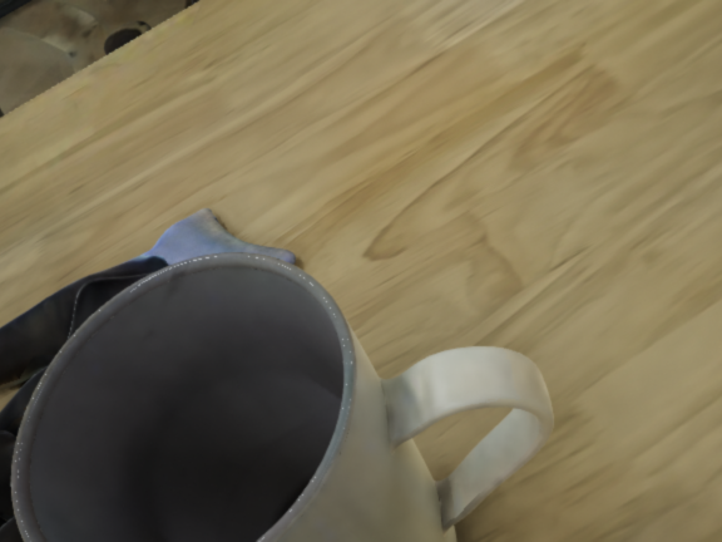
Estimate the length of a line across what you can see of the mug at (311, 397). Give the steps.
Actual span: about 12.5 cm
Edge pixels: (31, 397), (549, 397)
Apparent span = 549 - 31 = 518 px
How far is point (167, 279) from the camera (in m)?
0.205
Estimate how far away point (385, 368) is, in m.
0.321
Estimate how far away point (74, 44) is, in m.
1.888
